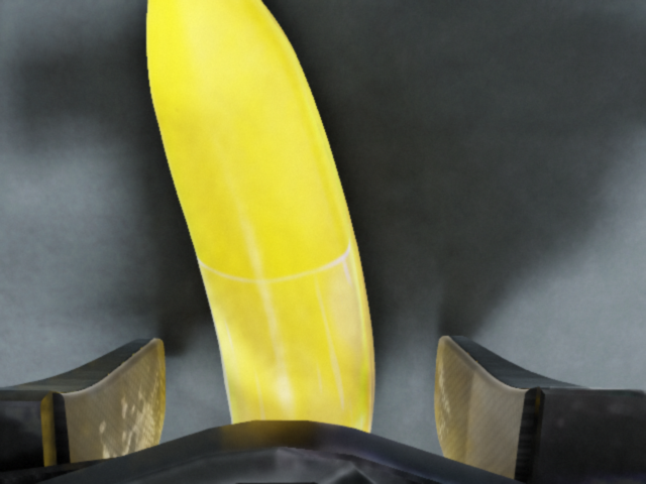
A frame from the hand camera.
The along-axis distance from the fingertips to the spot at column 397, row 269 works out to 0.007 metres.
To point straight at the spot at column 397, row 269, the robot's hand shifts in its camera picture up.
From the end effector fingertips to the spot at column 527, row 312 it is 0.059 metres.
